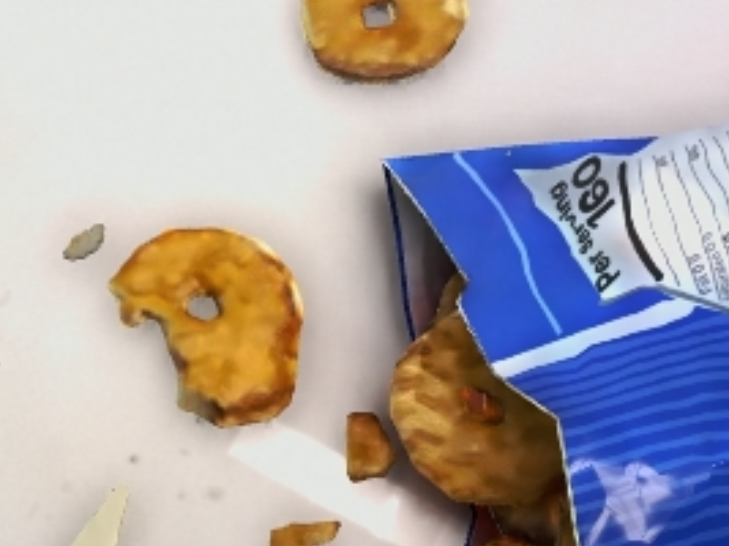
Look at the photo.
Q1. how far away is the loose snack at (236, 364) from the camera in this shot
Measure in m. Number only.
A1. 0.230

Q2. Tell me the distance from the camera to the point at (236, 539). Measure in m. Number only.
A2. 0.224

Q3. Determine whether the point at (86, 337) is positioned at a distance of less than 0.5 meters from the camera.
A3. yes

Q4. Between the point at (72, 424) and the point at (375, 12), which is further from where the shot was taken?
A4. point at (375, 12)

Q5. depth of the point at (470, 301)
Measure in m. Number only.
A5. 0.206

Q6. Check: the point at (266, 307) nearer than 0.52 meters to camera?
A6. yes

